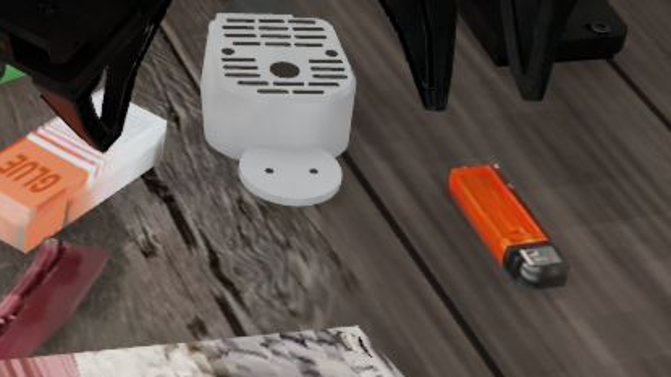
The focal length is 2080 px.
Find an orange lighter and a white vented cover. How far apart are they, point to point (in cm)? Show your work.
Orange lighter: at (479, 194), depth: about 91.6 cm
White vented cover: at (249, 89), depth: about 92.5 cm
Gap in the image plane: about 11.1 cm
Depth gap = 92.5 - 91.6 = 0.9 cm
Straight-line distance = sqrt(gap in the image plane^2 + depth gap^2) = sqrt(11.1^2 + 0.9^2) = 11.1 cm
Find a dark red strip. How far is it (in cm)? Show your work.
Location: (21, 316)
Opposite edges: (11, 281), (64, 323)
Size in the image = sqrt((64 - 11)^2 + (323 - 281)^2) = 68 px
True size: about 2.8 cm
Depth = focal length * true size / size in the image = 2080 * 2.8 / 68 = 85.6 cm
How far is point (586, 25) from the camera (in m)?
1.02
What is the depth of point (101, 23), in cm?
77.8
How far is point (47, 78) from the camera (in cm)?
78.0
